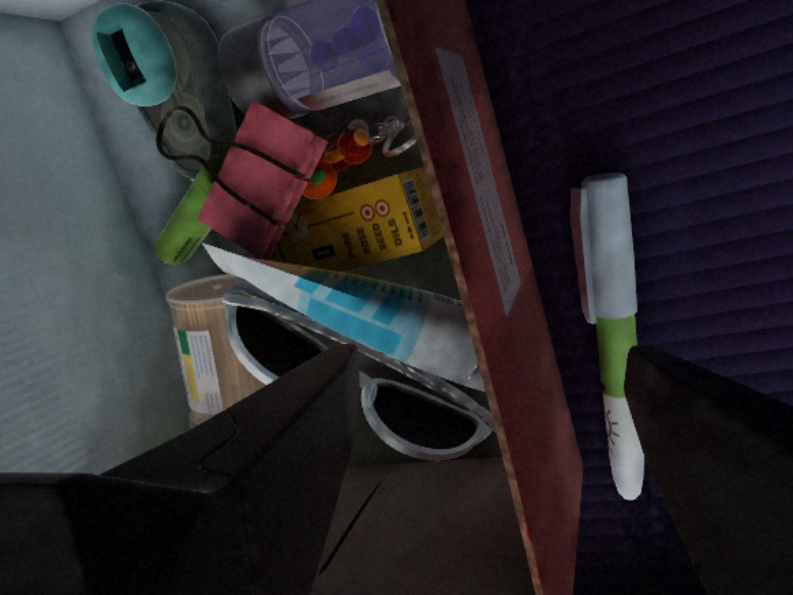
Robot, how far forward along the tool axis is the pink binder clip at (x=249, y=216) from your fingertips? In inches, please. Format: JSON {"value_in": 4.1}
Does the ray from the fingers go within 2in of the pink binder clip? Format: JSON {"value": false}
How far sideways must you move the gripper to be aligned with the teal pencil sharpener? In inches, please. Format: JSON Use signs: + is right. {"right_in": -5.0}
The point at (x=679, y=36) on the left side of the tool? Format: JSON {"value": false}
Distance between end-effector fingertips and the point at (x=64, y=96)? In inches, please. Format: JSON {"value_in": 10.5}
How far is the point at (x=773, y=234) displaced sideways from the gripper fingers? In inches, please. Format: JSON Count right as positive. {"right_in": 4.3}
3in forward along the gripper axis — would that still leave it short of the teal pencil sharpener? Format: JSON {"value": true}
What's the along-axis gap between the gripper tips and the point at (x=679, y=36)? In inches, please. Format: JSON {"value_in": 4.4}
